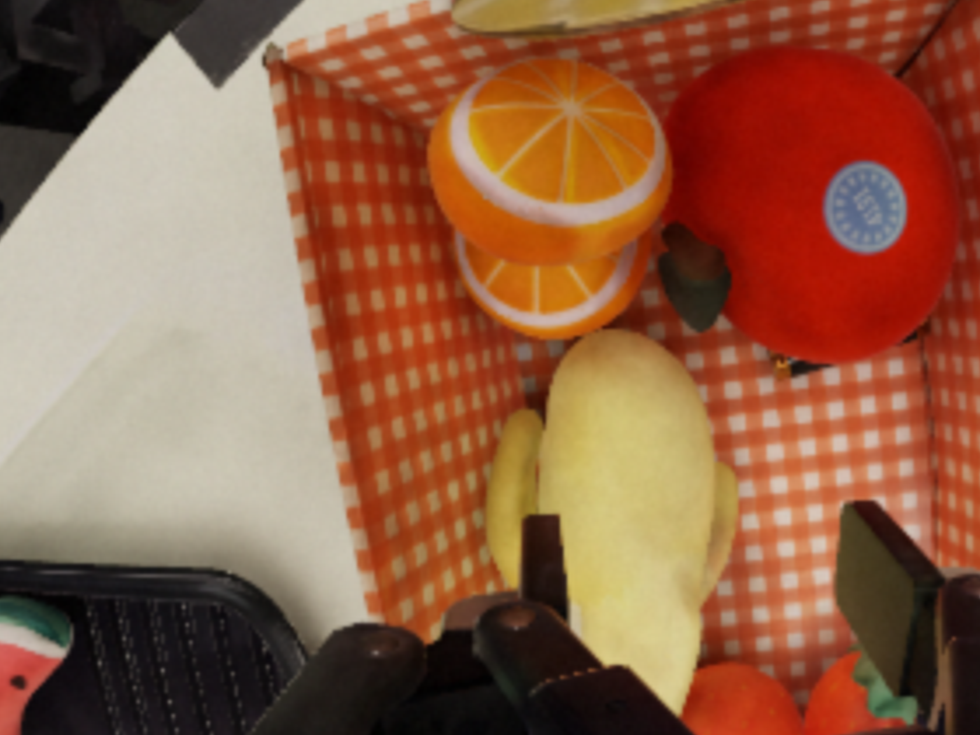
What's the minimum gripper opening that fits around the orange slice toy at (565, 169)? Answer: 56 millimetres
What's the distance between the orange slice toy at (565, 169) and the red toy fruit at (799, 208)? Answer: 52 millimetres
